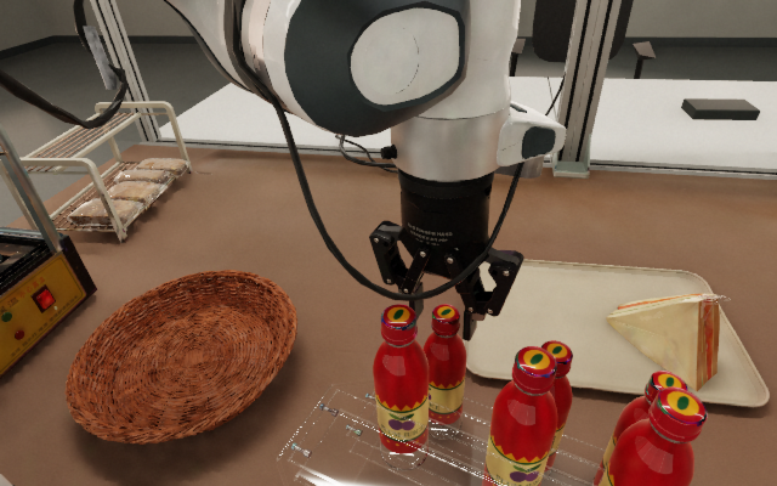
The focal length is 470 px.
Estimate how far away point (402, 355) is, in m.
0.372
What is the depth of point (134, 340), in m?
0.697
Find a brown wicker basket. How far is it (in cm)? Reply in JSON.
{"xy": [118, 422], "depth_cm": 57.4}
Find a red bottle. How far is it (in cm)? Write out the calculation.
Pixel: (400, 385)
Edge pixels: (373, 382), (428, 382)
Size in the image = 428 - 373 = 55 px
Real size ~ 4.6 cm
Depth = focal length * real size / size in the image = 470 * 4.6 / 55 = 39.3 cm
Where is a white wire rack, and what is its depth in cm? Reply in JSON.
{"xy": [103, 197], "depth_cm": 87.5}
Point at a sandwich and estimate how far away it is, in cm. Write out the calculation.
Pixel: (662, 322)
Edge pixels: (651, 359), (697, 294)
Size in the image = sqrt((697 - 651)**2 + (359 - 294)**2) = 80 px
Real size ~ 10.9 cm
Depth = focal length * real size / size in the image = 470 * 10.9 / 80 = 64.0 cm
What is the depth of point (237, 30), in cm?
26.3
